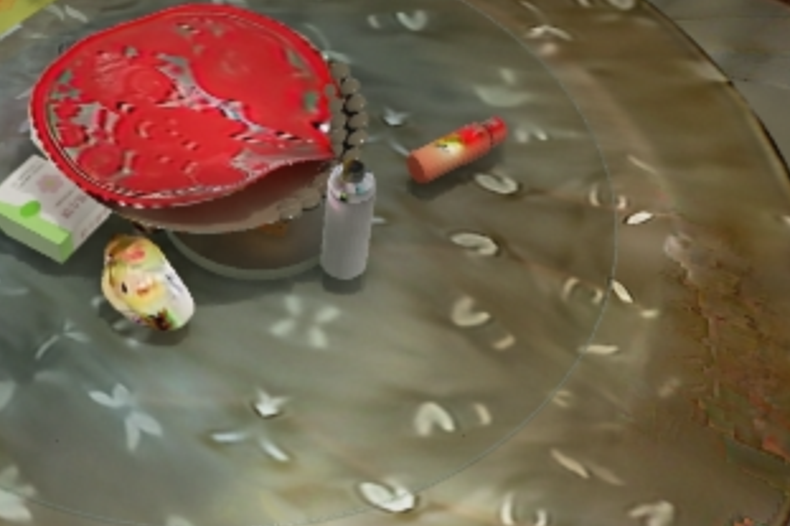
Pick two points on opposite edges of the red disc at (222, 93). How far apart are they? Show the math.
Physical span ~ 32.3 cm
Opposite edges: (43, 150), (324, 62)
Apparent span = sqrt((324 - 43)**2 + (150 - 62)**2) = 294 px
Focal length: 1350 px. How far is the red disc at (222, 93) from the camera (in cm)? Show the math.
Distance from the camera = focal length * physical span / apparent span = 1350 * 32.3 / 294 = 148.3 cm
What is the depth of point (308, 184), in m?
1.387
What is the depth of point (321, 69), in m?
1.482
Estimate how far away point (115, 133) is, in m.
1.381
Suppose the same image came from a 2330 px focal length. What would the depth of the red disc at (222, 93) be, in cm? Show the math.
Distance from the camera = focal length * physical span / apparent span = 2330 * 32.3 / 294 = 256.0 cm
